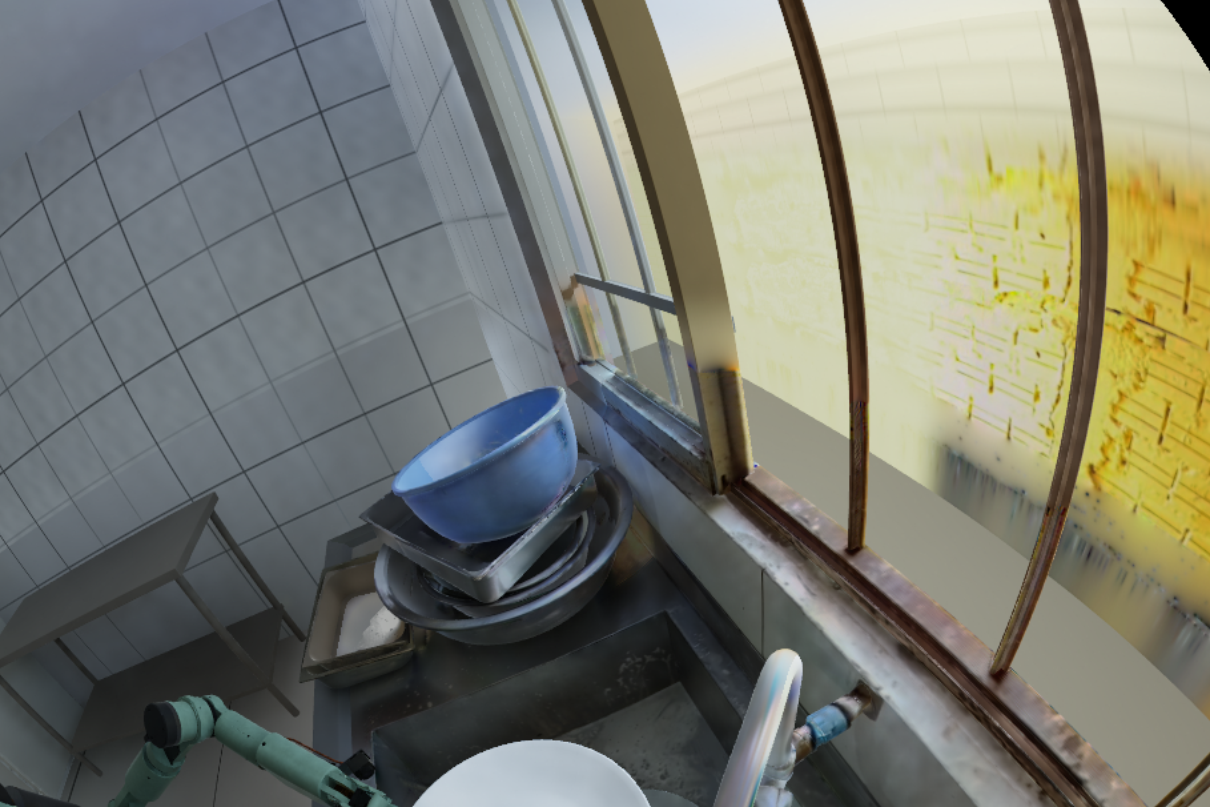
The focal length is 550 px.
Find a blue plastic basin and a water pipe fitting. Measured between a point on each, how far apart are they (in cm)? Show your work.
Blue plastic basin: pixel (442, 485), depth ≈ 72.7 cm
Water pipe fitting: pixel (855, 703), depth ≈ 37.5 cm
Gap across the image ≈ 42.8 cm
Depth gap = 72.7 − 37.5 = 35.2 cm
Straight-line distance = √(gap across the image² + depth gap²) = √(42.8² + 35.2²) = 55.4 cm
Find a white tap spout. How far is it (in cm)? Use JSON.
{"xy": [756, 746], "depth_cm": 20.1}
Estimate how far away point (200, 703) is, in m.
0.558
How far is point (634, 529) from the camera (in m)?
0.997
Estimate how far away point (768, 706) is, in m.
0.212
